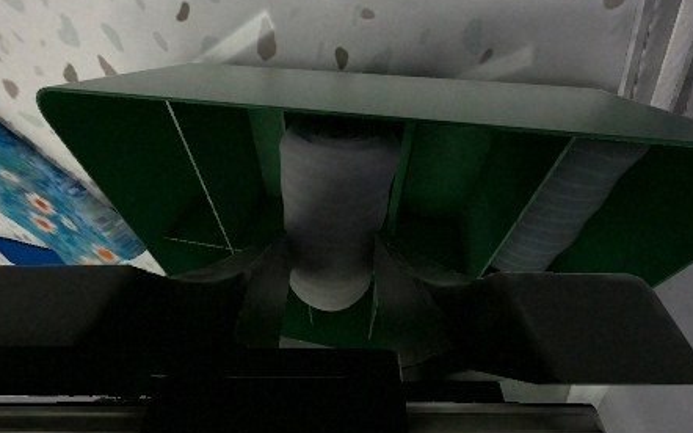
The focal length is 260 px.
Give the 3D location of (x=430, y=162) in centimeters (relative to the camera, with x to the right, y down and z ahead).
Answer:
(6.2, -3.9, 19.9)

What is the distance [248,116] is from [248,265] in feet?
0.498

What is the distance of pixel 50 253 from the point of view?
0.420 metres

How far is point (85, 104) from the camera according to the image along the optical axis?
0.140 metres

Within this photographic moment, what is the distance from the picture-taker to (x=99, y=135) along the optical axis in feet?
0.490

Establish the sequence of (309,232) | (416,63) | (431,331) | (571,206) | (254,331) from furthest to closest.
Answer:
(416,63) > (571,206) > (309,232) > (254,331) > (431,331)

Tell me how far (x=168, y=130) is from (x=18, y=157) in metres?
0.224

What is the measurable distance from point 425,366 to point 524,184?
10.9 cm

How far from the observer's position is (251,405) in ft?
0.090

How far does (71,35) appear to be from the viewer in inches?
7.30

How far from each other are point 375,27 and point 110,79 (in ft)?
0.469

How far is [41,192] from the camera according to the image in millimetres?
292

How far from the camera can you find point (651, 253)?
132 millimetres

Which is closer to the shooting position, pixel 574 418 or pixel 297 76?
pixel 574 418

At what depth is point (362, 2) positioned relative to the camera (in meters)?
0.149

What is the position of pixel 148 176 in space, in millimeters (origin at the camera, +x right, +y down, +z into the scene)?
(-144, -28, 183)
